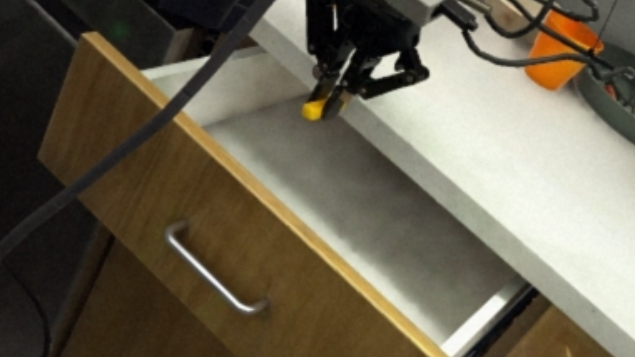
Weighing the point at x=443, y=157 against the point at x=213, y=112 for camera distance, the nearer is the point at x=443, y=157.
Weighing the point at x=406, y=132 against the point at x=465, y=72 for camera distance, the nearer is the point at x=406, y=132.
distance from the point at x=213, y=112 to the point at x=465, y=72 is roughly 29.4 cm
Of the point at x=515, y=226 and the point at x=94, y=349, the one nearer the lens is the point at x=515, y=226.
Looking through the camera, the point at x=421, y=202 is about 105.9 cm away.
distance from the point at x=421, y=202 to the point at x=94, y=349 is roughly 49.5 cm
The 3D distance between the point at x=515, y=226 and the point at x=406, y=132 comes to 13.6 cm.
